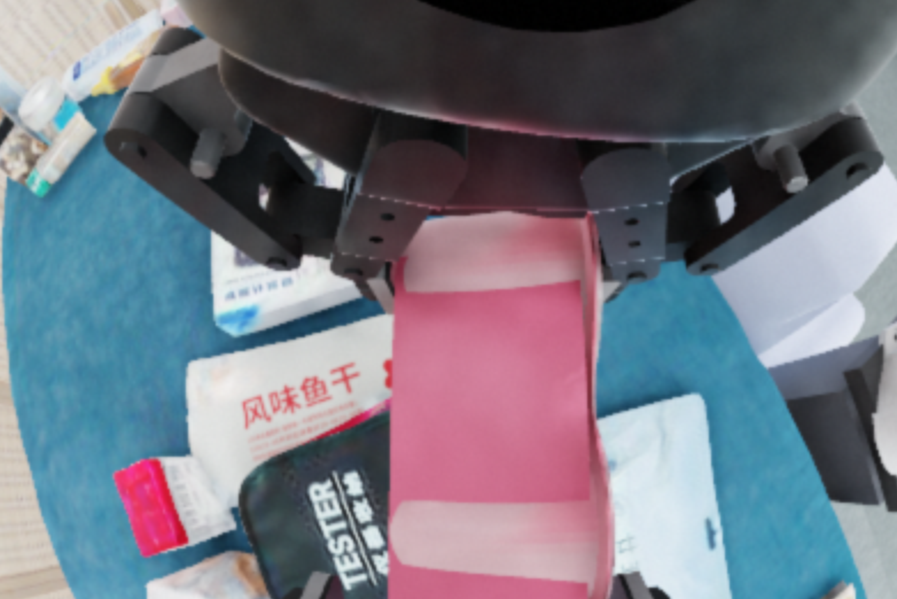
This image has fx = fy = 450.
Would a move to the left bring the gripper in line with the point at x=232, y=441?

Yes.

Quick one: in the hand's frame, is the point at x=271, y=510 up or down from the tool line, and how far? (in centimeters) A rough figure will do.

You'd move 6cm down.

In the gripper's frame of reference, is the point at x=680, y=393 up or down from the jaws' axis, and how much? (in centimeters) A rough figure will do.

The gripper should go 2cm down.

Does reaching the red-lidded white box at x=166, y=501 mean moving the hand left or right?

left

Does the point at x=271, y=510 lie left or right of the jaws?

The answer is left.

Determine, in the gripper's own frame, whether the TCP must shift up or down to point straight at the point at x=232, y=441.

Move down.

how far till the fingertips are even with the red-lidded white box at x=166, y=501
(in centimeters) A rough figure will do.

The red-lidded white box at x=166, y=501: 11cm.

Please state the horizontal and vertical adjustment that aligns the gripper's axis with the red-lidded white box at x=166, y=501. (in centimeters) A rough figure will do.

Move 20cm to the left and 7cm down.

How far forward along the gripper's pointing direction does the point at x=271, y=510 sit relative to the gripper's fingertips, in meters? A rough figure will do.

Approximately 0.11m.

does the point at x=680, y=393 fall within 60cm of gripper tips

Yes.

